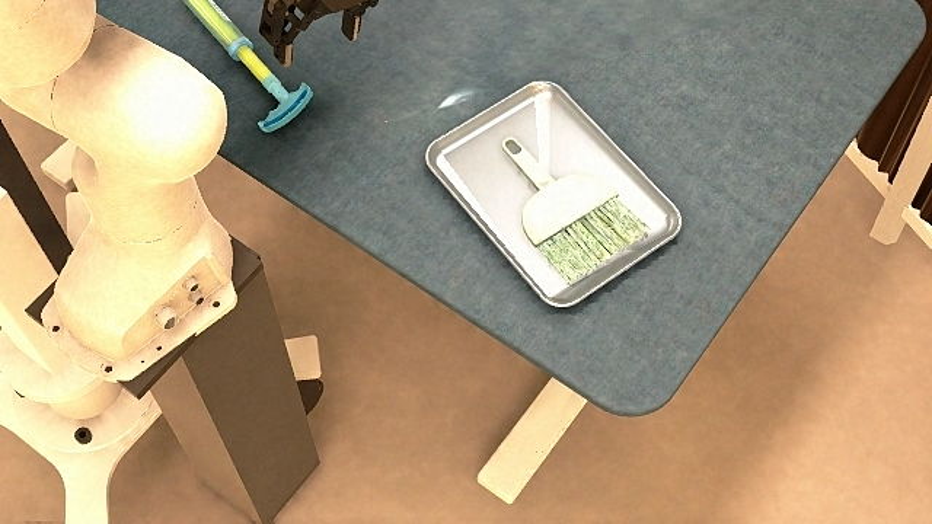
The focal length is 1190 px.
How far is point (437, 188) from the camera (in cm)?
141.1
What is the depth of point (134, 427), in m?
1.81
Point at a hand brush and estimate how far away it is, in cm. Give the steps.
Pixel: (578, 198)
Endpoints: (502, 143), (611, 257)
Size in pixels = sqrt((611 - 502)**2 + (257 - 143)**2) = 158 px
Real size ~ 19.5 cm
Distance = focal length * real size / size in pixels = 1190 * 19.5 / 158 = 146.9 cm
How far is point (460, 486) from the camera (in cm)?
197.9
